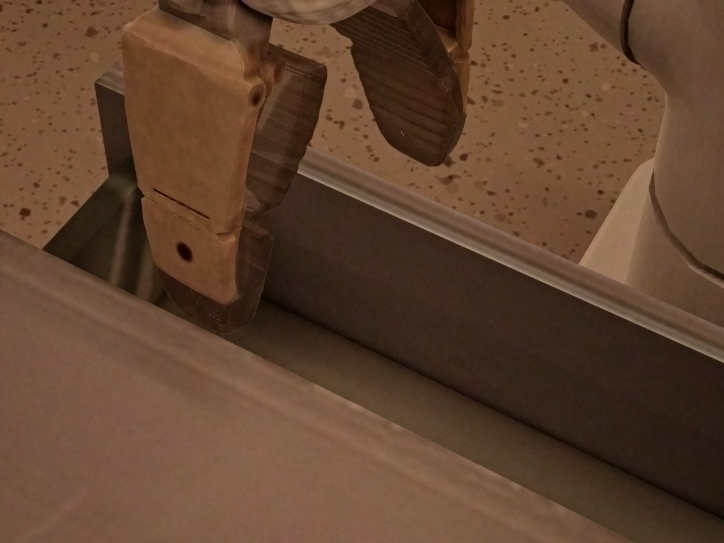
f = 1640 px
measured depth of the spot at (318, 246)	837 mm
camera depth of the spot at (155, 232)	458 mm
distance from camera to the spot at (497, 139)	1848 mm
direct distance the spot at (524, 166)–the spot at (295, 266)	992 mm
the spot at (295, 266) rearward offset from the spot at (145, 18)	435 mm
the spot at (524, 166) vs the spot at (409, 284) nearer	the spot at (409, 284)
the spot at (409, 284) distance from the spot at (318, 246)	53 mm
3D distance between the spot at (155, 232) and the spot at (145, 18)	63 mm
